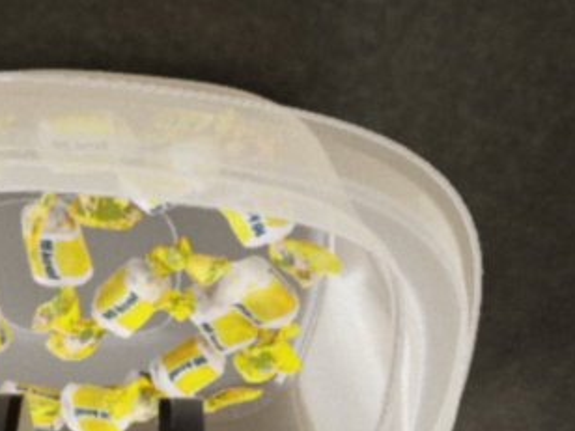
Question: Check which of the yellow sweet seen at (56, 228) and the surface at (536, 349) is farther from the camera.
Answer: surface at (536, 349)

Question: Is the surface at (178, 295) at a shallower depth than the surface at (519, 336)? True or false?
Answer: true

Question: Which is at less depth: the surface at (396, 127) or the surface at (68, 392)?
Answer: surface at (396, 127)

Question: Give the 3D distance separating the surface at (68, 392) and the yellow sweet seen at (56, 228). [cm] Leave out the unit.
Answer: 6.5

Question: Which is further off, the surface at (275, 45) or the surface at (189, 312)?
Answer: surface at (189, 312)

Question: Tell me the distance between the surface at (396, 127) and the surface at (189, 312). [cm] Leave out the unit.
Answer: 7.2

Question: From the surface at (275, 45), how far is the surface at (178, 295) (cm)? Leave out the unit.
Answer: 7.2

